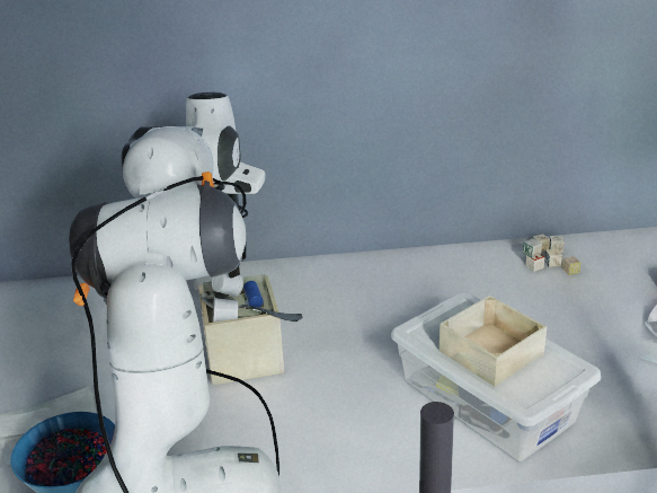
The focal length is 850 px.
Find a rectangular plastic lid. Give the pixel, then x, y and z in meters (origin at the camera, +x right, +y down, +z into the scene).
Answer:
(523, 399), at (0.322, 0.253, 1.413)

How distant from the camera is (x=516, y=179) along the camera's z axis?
6.556 ft

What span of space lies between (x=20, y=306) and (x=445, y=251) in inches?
38.67

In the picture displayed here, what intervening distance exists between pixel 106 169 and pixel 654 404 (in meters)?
1.22

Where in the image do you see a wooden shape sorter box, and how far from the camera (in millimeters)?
(238,340), 1616 millimeters

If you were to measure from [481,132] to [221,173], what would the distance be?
74.5 centimetres

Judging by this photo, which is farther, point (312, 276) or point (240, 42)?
point (312, 276)

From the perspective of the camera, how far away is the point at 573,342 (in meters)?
1.73

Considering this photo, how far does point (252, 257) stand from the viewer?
2.04m

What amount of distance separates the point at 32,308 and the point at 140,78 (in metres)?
0.57

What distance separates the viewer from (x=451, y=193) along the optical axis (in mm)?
1999

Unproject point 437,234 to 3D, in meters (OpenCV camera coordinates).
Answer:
(0.263, -0.030, 2.053)

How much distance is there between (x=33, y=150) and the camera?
1.84m

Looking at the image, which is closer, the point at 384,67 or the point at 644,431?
the point at 644,431

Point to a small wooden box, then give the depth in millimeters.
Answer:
(502, 337), 1554 millimeters

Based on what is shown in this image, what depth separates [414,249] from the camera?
2055 millimetres

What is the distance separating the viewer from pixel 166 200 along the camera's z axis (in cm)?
105.0

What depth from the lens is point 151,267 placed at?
0.99 meters

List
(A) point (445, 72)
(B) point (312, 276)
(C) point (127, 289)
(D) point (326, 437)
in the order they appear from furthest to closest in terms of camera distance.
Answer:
(B) point (312, 276), (A) point (445, 72), (D) point (326, 437), (C) point (127, 289)

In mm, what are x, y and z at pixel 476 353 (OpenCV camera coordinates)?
(251, 182, 1452)
